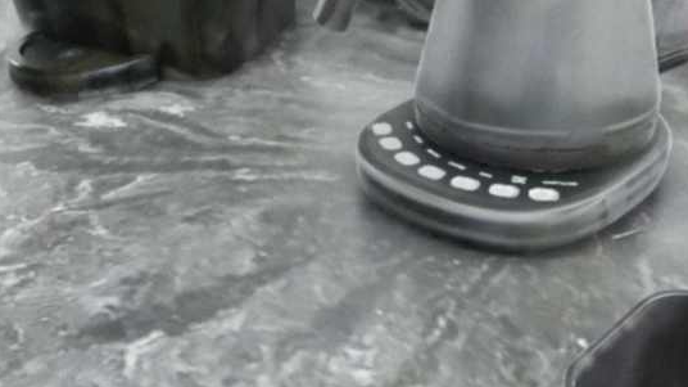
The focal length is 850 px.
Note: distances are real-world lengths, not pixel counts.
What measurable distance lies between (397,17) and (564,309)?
1.459 ft

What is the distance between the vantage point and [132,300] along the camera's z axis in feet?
1.393

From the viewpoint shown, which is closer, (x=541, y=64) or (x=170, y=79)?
(x=541, y=64)

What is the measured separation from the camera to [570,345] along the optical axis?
1.261 ft

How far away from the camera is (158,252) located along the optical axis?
18.15 inches

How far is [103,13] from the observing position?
0.661m

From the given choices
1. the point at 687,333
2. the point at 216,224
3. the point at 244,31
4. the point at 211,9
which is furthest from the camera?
the point at 244,31

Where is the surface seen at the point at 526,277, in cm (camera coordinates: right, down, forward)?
(9.2, 4.2, 43.0)

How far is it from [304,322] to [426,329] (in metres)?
0.057

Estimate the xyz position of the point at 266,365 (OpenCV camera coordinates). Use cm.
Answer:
(-3.4, 7.6, 37.9)

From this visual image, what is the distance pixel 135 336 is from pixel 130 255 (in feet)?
0.231

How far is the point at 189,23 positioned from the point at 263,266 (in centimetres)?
26.5

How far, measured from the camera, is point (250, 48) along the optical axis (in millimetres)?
702

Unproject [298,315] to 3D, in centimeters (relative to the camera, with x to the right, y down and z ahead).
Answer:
(-2.2, 5.8, 40.9)

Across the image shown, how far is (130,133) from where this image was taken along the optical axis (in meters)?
0.592

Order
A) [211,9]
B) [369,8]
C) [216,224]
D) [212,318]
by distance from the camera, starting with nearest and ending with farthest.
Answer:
[212,318] → [216,224] → [211,9] → [369,8]

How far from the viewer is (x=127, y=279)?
0.440 metres

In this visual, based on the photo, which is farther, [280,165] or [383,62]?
[383,62]

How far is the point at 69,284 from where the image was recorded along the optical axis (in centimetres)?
43.8

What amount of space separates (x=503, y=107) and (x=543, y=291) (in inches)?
3.89

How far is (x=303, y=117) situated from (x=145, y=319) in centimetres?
23.4

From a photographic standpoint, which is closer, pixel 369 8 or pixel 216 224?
pixel 216 224

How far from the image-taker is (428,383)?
0.366m
